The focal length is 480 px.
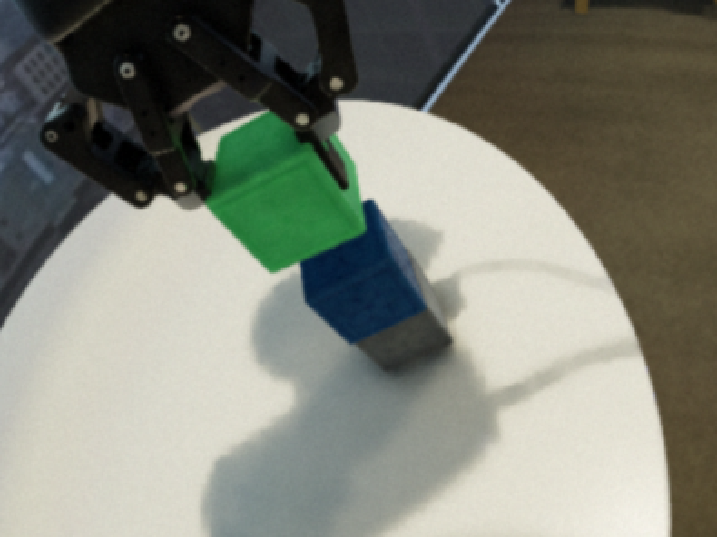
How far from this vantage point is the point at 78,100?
0.165 metres

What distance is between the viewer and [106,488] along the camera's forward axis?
1.306ft

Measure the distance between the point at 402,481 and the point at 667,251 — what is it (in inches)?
39.73

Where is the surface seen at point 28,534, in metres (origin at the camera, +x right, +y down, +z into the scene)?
(-0.387, 0.309, 0.412)

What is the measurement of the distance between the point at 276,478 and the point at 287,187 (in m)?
0.230

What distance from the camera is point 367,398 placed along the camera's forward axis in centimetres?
33.4

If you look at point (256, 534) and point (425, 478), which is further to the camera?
point (256, 534)

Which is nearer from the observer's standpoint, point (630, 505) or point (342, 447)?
point (630, 505)

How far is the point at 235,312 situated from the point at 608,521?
354mm

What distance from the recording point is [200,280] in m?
0.504

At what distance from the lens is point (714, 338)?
82.5 centimetres

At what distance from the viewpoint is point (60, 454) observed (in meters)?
0.457

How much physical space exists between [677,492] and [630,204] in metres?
0.737

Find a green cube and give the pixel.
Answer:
(275, 214)

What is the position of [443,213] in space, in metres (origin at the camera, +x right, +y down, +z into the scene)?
(0.072, -0.046, 0.400)

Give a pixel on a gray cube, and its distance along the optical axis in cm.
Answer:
[432,325], 30.5 cm

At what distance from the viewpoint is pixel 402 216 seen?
0.420 m

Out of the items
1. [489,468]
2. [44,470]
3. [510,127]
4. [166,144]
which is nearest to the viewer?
[166,144]

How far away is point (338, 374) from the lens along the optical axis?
35.7 cm
